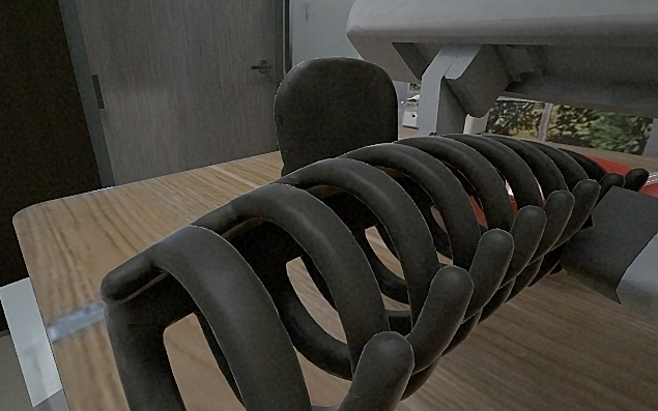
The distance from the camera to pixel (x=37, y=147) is 42.5 inches.
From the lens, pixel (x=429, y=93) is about 4.4 inches away.
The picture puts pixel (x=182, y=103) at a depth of 60.4 inches.
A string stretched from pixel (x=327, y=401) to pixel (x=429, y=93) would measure 5.1 inches.
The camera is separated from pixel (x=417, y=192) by 3.6 inches.
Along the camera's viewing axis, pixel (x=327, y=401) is 5.8 inches out.
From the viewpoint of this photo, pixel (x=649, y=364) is 7.4 inches away.
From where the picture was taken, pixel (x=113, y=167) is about 54.0 inches away.
